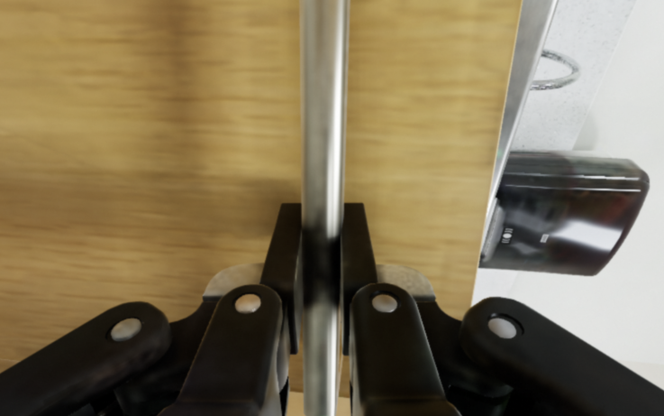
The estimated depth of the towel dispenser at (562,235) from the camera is thirty-five inches.
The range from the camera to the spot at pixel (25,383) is two inches.
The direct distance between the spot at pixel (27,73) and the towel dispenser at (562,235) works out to forty-one inches.
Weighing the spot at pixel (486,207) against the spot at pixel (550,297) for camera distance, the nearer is the spot at pixel (486,207).
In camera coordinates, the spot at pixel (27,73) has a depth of five inches.
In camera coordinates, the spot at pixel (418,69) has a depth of four inches.
